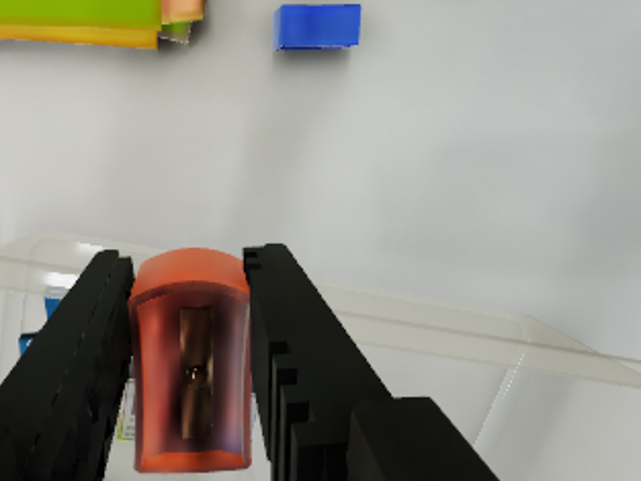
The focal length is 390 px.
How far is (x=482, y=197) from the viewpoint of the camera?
17.8 centimetres

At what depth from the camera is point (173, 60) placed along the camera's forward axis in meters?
0.12

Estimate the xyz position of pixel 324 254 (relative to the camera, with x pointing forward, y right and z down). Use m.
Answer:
(0.168, -0.003, 0.003)

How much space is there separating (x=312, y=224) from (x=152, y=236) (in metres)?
0.06

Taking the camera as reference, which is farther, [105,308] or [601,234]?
[601,234]

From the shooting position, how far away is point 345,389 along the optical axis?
3.9 centimetres

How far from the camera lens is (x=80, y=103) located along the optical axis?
0.377 ft

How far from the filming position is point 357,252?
0.17 meters

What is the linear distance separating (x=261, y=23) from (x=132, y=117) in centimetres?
5.7

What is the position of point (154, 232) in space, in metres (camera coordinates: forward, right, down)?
(0.143, -0.068, -0.005)

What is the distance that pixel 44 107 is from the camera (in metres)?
0.11

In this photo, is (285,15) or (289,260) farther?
(285,15)

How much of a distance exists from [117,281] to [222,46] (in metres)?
0.10

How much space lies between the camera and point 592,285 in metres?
0.21

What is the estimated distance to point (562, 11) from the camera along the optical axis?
0.16 m

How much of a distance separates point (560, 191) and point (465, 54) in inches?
2.77

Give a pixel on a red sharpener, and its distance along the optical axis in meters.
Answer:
(181, 410), 0.063 meters

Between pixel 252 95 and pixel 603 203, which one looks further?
pixel 603 203
